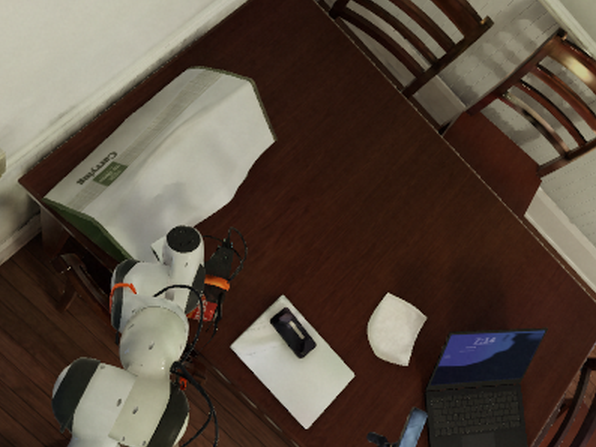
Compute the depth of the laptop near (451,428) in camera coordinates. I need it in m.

2.16 m

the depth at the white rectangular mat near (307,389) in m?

2.07 m

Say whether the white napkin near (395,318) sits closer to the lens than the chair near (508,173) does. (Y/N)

Y

